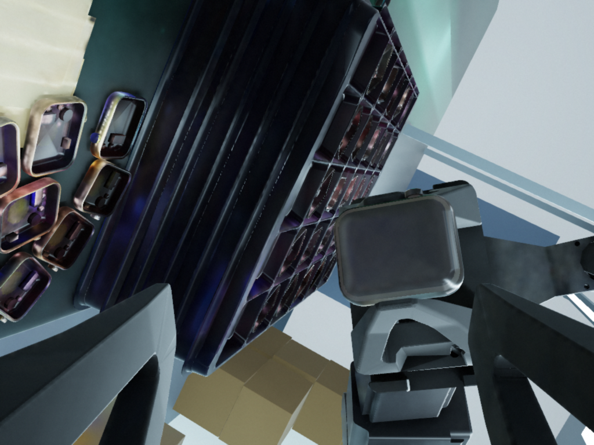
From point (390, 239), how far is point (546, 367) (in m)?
0.13

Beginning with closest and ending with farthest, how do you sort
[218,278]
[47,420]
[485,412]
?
[47,420], [485,412], [218,278]

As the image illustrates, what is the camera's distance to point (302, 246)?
568mm

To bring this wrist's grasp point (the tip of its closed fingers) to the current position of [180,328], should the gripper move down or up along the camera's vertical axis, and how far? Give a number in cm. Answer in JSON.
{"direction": "down", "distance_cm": 6.1}

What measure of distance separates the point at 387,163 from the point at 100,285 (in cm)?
153.8

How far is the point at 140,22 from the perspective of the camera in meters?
0.37

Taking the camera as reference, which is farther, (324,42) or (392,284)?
(324,42)

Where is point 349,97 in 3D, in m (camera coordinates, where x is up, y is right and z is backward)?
(0.100, 0.042, -0.475)

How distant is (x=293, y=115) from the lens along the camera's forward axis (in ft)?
1.33

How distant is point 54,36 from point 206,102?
133 mm

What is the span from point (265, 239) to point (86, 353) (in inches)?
13.52

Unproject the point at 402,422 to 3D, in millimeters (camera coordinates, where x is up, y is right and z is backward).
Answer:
(-177, 93, -522)

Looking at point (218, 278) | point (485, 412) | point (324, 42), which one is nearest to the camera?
point (485, 412)

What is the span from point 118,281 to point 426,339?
0.875 feet

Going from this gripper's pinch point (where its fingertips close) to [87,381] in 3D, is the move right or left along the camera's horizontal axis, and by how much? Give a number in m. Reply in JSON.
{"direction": "left", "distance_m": 0.031}

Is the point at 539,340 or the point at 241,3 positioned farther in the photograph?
the point at 241,3

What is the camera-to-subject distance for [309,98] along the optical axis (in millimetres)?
398

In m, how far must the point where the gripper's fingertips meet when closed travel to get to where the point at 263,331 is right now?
0.47

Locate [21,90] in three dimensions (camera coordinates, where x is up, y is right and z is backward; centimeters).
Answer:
(6.7, -14.0, -30.2)

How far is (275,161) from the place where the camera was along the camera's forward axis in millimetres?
401

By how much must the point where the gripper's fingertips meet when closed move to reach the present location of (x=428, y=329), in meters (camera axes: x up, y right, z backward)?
(-0.030, 0.054, -0.146)

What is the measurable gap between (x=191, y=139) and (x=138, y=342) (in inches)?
13.64

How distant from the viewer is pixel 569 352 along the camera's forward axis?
0.253 ft

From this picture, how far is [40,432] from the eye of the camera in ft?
0.20

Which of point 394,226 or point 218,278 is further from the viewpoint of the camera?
point 218,278

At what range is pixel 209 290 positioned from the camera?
1.427 feet

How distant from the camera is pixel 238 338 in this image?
1.687 ft
